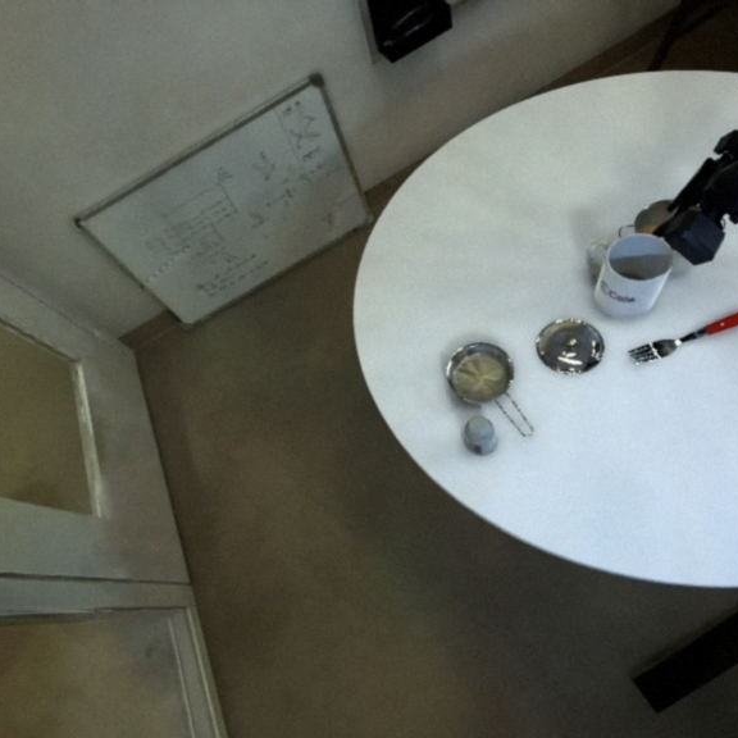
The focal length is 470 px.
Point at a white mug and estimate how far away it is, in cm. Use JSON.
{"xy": [622, 281], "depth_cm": 64.5}
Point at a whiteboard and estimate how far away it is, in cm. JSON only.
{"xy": [214, 210], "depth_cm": 162.9}
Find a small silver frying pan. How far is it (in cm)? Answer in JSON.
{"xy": [472, 374], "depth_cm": 74.6}
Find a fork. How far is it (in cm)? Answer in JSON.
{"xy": [661, 347], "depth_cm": 67.9}
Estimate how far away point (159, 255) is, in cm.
167.2
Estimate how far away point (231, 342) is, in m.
1.876
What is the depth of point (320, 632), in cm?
133.5
